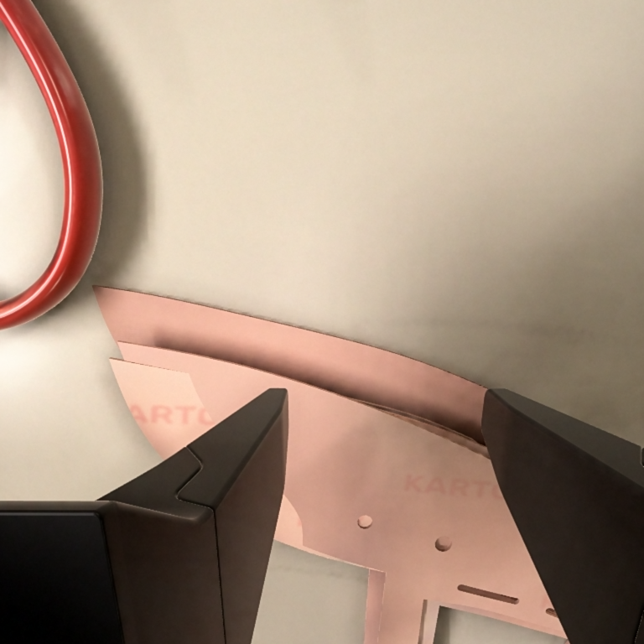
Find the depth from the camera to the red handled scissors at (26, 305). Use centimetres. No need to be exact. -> 13 centimetres
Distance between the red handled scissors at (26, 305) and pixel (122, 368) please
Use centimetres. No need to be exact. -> 3 centimetres
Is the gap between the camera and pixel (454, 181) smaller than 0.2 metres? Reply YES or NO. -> YES
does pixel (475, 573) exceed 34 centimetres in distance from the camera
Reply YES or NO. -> NO
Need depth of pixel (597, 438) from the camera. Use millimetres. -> 77 millimetres
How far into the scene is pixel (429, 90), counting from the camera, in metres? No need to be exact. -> 0.13 metres
